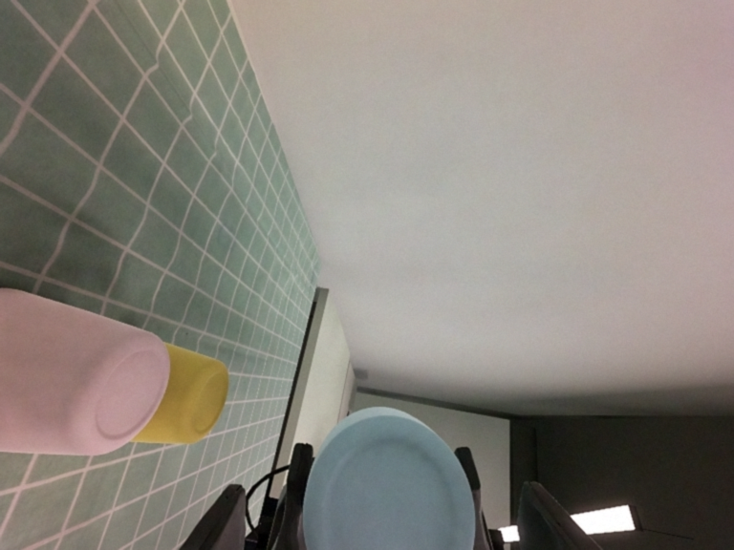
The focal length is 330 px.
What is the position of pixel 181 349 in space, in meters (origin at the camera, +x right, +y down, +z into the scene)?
(-0.137, 0.055, 0.243)

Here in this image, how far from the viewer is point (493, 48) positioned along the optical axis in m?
0.327

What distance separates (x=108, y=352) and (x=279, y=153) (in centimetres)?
42.1

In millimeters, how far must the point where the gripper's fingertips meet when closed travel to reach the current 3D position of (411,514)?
12

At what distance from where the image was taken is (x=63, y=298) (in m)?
0.202

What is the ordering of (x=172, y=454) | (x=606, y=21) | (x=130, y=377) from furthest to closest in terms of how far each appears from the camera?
1. (x=172, y=454)
2. (x=606, y=21)
3. (x=130, y=377)

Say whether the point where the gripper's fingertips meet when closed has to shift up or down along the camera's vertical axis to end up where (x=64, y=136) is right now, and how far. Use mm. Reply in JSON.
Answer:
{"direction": "up", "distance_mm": 159}

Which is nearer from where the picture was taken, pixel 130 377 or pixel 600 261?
pixel 130 377

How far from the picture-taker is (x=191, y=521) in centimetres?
40.5

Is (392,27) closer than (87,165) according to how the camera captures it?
No

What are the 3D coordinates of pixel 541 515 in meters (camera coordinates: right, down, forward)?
(0.054, 0.075, 0.102)

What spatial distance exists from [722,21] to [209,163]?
47.0 centimetres

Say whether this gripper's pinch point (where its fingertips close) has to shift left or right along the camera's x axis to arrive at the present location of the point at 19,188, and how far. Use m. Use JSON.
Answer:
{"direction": "left", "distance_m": 0.187}

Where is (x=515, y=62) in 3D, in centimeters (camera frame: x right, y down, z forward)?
(15.2, -21.7, 33.6)

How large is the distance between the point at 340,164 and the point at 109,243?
0.357m

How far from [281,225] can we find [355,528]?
50.2 cm

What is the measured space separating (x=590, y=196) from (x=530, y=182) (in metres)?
0.093

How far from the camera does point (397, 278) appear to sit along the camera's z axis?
2.965 feet

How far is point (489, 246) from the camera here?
0.671 m

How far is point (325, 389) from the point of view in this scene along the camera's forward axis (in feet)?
4.365

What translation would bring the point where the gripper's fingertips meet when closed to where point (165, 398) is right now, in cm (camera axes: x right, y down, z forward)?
(-13.5, -0.1, 9.5)

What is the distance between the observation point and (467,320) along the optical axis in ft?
3.730

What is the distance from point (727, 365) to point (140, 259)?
165.3cm

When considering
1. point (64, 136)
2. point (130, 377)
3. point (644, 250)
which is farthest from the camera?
point (644, 250)

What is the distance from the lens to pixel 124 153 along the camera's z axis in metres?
0.231

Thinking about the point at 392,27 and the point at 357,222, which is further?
the point at 357,222

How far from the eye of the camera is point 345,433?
0.117m
